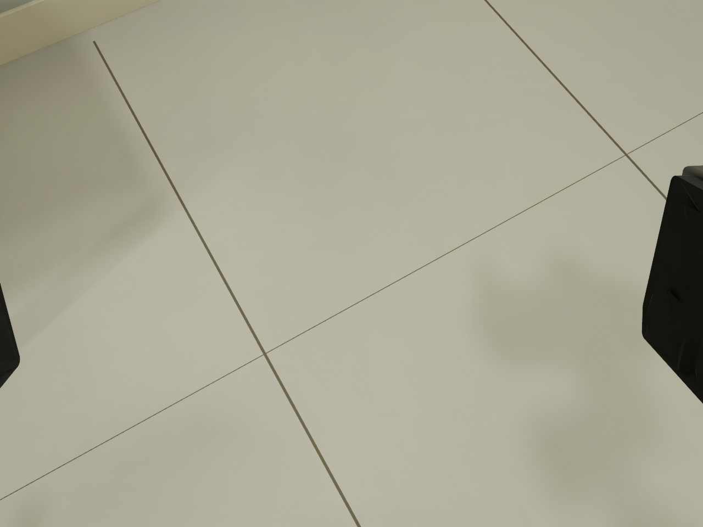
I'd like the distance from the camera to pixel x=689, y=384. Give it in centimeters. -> The camera is 7.5 cm from pixel x=689, y=384.
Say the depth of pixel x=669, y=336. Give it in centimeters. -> Roughly 7.9 cm.
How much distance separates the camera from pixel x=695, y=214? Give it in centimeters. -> Its depth is about 7.2 cm.
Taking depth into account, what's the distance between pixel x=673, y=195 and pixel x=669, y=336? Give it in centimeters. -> roughly 1.8 cm
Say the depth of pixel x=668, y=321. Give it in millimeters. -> 79 mm from the camera.
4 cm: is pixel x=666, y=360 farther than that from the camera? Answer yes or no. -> Yes
